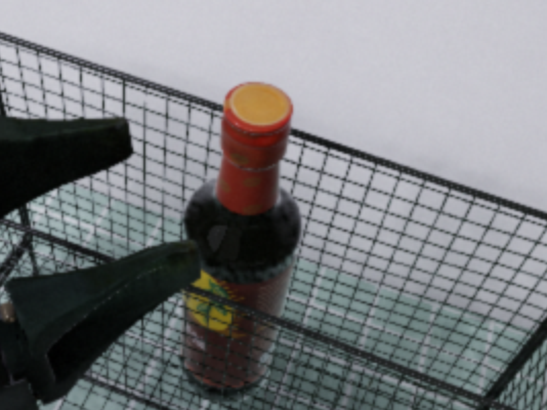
Prompt: i need the depth for the spot at pixel (486,216)
I need it in centimetres. Roughly is fine. Reply in plain English.
Response: Somewhere near 54 cm.

Prompt: Please report the distance between the lens and the spot at pixel (371,320). I need it in centimetres. Roughly is fine. Reply in plain English.
Response: It's roughly 61 cm from the lens.

Prompt: What distance is the spot at pixel (220,236) from the camera at (centimetres)? Roughly is fine. Reply in plain English.
Response: Roughly 38 cm.

Prompt: What's the spatial distance between the spot at pixel (158,50) and the spot at pixel (44,128) (centimetres)? Roughly is fine. Reply in plain English.
Response: roughly 22 cm

Prompt: What distance is the spot at pixel (44,128) from the camera at (centimetres)? Roughly is fine. Reply in plain English.
Response: 32 cm or so.

Prompt: Given 130 cm, is the spot at pixel (158,50) nearer the camera than that? Reply YES or NO.
Response: YES.

Prompt: Range to the spot at pixel (253,171) (centimetres)? Roughly is fine. Reply in plain English.
Response: Maybe 35 cm.

Prompt: Estimate depth: the spot at pixel (113,162). I need it in centimetres. Roughly is fine. Reply in plain English.
Response: Somewhere near 34 cm.

